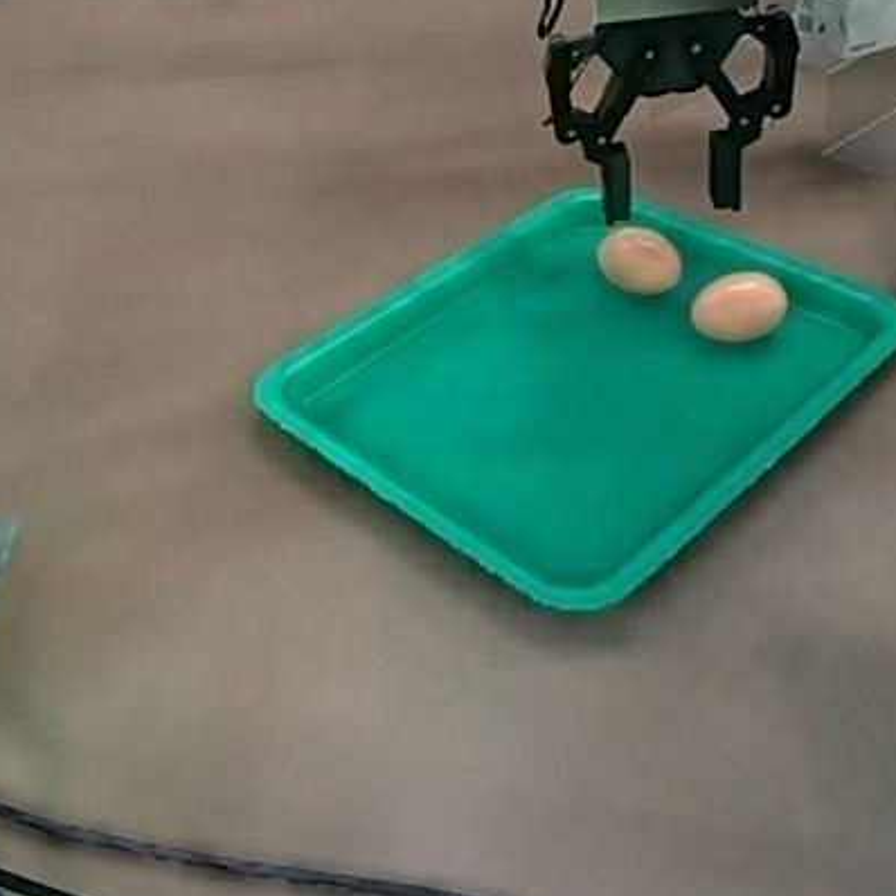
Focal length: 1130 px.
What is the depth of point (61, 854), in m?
0.475
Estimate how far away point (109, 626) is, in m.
0.569
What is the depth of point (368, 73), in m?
1.080
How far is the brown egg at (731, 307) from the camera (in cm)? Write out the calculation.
True span ~ 5.5 cm
Endpoints: (691, 307), (785, 307)
Apparent span = 785 - 691 = 94 px
Depth = focal length * true span / apparent span = 1130 * 5.5 / 94 = 66.1 cm
